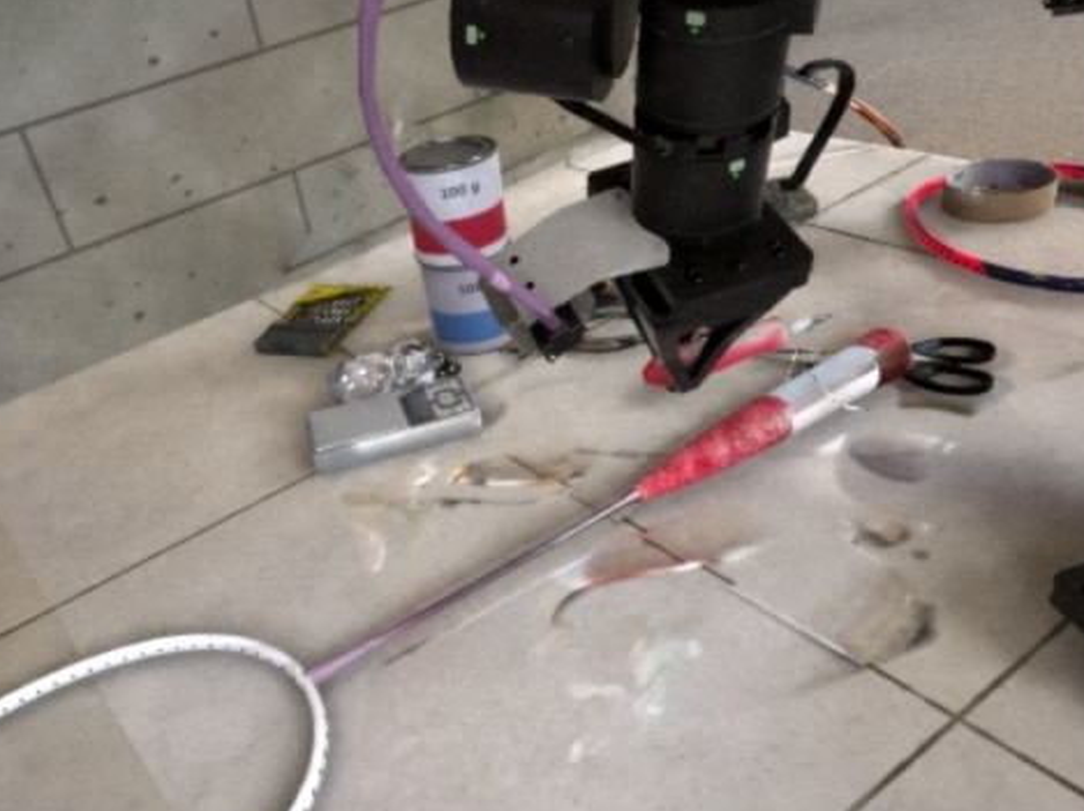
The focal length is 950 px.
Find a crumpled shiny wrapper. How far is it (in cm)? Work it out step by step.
Position in the image: (373, 380)
Opposite edges: (328, 384), (450, 353)
Size in pixels = √((450 − 328)² + (384 − 353)²) = 126 px
Real size ≈ 9.3 cm
Distance = focal length × real size ÷ size in pixels = 950 × 9.3 ÷ 126 = 70.1 cm
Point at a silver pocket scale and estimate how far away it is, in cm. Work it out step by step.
Position in the image: (359, 428)
Opposite edges: (309, 446), (476, 402)
Size in pixels = √((476 − 309)² + (446 − 402)²) = 173 px
Real size ≈ 11.7 cm
Distance = focal length × real size ÷ size in pixels = 950 × 11.7 ÷ 173 = 64.2 cm
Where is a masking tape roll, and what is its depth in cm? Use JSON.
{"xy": [962, 199], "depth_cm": 77.1}
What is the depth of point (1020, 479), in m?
0.524
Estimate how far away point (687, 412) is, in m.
0.630
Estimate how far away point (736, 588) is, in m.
0.495
